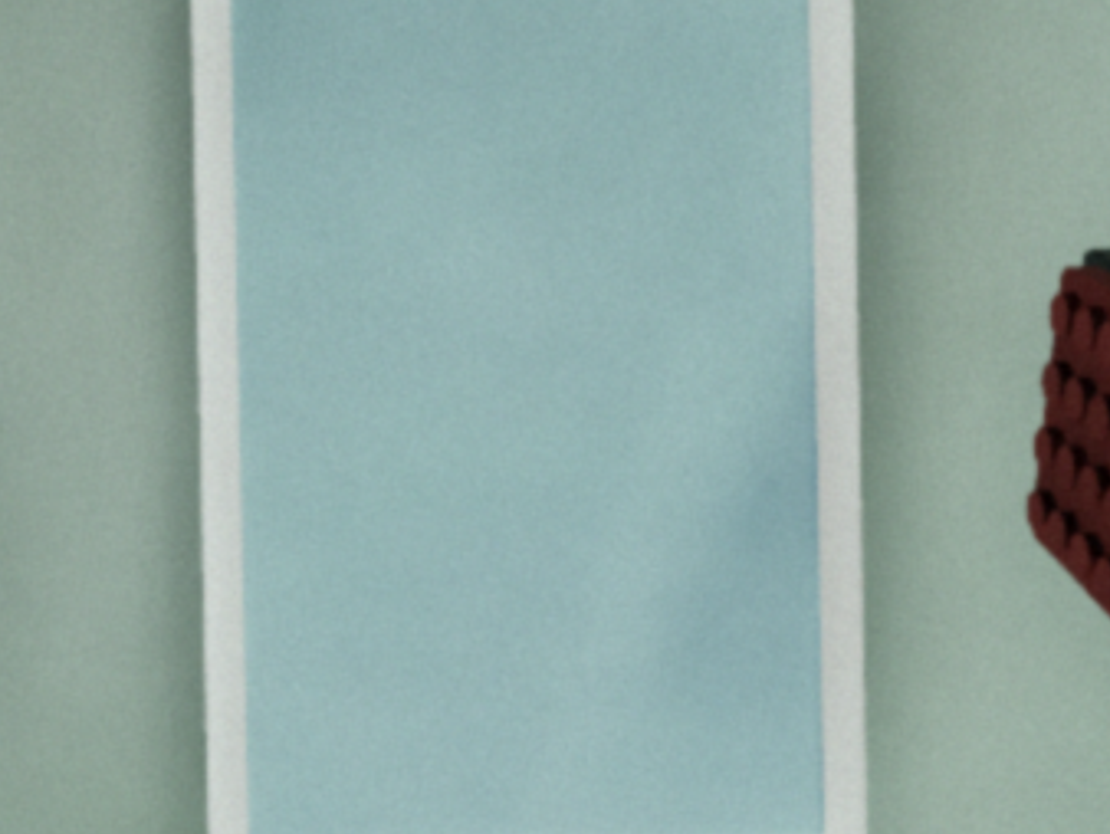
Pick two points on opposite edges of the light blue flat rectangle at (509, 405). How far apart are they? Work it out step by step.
Real size: about 5.5 cm
Edge pixels: (239, 410), (817, 400)
Size in the image = sqrt((817 - 239)^2 + (410 - 400)^2) = 578 px
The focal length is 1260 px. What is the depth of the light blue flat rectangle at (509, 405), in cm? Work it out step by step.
Depth = focal length * real size / size in the image = 1260 * 5.5 / 578 = 12.0 cm
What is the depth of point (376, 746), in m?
0.12
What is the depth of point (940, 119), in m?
0.15
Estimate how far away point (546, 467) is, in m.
0.12
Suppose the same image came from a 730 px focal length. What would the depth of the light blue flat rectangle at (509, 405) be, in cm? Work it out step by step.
Depth = focal length * real size / size in the image = 730 * 5.5 / 578 = 6.9 cm
